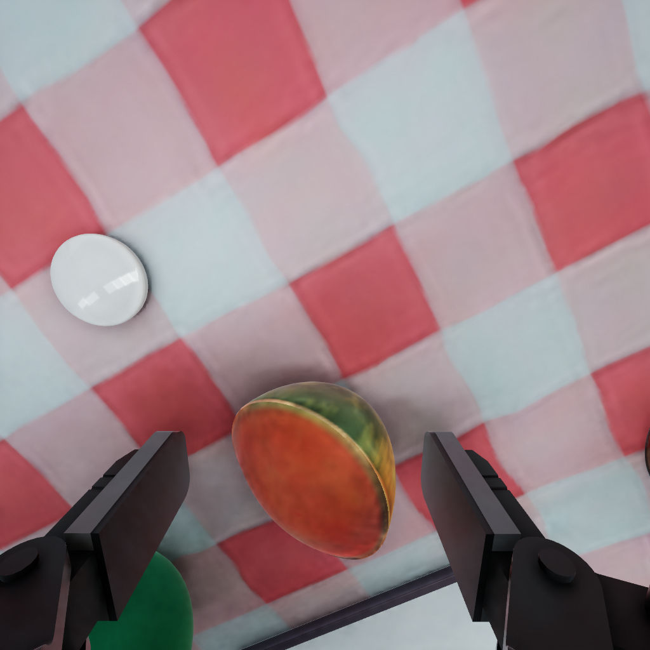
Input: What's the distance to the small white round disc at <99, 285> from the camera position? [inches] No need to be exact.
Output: 4
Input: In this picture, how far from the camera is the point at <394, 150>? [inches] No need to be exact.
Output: 4
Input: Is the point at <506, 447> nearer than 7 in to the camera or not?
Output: Yes.
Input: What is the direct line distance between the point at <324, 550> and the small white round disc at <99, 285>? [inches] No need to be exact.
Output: 4
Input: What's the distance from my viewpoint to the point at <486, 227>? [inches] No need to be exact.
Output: 4
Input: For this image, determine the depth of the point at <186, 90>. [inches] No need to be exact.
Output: 4
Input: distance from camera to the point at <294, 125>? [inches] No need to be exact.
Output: 4
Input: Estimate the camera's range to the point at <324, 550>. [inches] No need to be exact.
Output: 4
